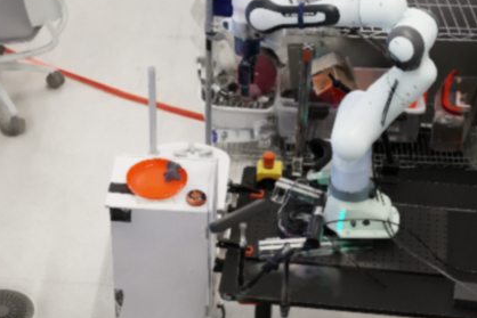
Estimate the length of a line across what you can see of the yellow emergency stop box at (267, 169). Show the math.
Real size ≈ 11.2 cm
Edges: (266, 187), (270, 151)
Size in pixels = √((270 - 266)² + (187 - 151)²) = 36 px
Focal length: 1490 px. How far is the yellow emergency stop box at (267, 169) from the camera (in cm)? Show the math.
Distance from the camera = focal length · real size / size in pixels = 1490 · 11.2 / 36 = 463.6 cm
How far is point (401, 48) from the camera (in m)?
3.880
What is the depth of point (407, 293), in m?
4.249
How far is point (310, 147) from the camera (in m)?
4.596
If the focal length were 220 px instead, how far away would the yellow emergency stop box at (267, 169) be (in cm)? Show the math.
Distance from the camera = focal length · real size / size in pixels = 220 · 11.2 / 36 = 68.4 cm
